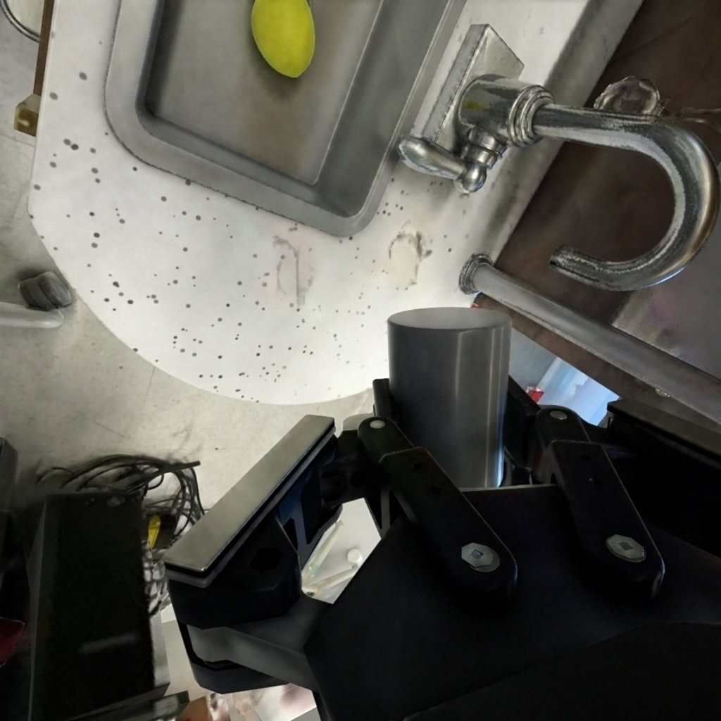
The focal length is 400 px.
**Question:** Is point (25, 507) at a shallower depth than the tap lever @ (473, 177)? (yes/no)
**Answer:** no

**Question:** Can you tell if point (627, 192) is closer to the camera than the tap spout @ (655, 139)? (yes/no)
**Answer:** no

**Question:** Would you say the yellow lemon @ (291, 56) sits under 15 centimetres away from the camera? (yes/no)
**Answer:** no

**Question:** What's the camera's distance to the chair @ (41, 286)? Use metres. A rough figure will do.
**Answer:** roughly 0.68 metres

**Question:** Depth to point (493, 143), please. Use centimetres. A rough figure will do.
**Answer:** roughly 29 centimetres

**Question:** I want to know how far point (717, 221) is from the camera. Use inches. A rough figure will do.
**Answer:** roughly 11 inches

